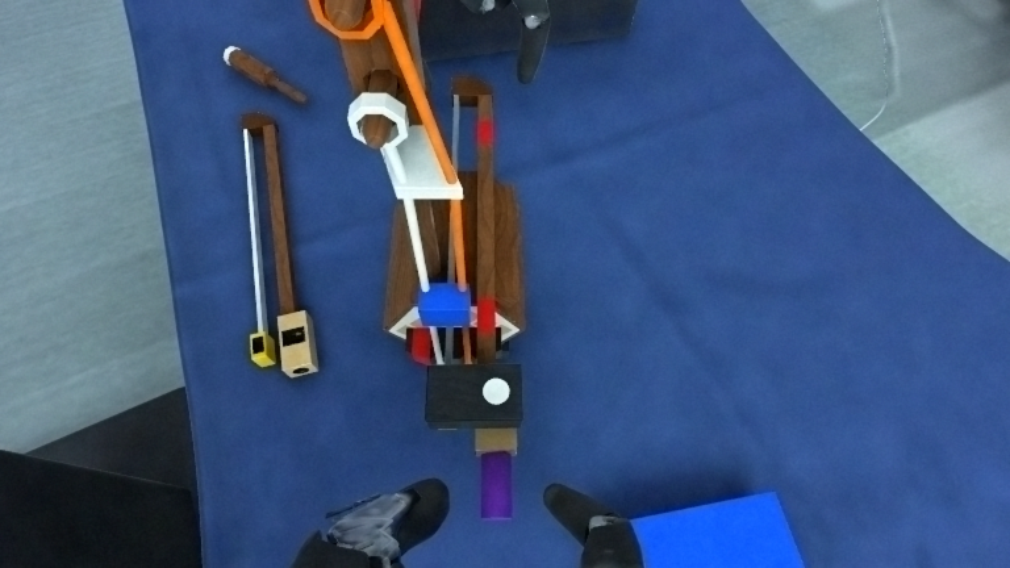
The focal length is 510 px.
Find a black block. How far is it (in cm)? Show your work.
Pixel: (451, 391)
Edges: (426, 397), (523, 397)
Apparent size = 523 − 426 = 97 px
Real size ≈ 4.0 cm
Distance = focal length × real size / apparent size = 510 × 4.0 / 97 = 21.0 cm
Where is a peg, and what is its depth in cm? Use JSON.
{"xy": [240, 65], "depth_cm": 44.4}
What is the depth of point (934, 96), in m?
1.503
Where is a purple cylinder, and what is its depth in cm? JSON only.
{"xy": [491, 496], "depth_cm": 20.9}
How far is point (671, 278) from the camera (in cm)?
37.5
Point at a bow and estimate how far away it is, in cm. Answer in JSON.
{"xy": [299, 355], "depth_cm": 32.1}
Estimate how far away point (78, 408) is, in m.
1.014
